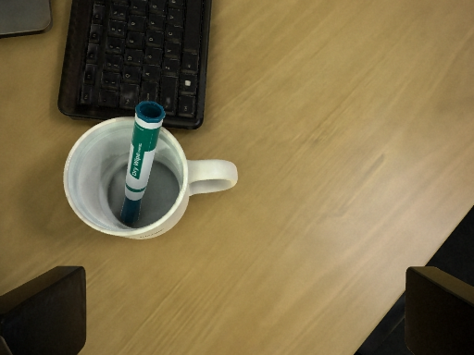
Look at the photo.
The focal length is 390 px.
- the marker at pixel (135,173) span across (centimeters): 1.7
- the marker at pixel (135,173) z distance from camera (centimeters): 30.4
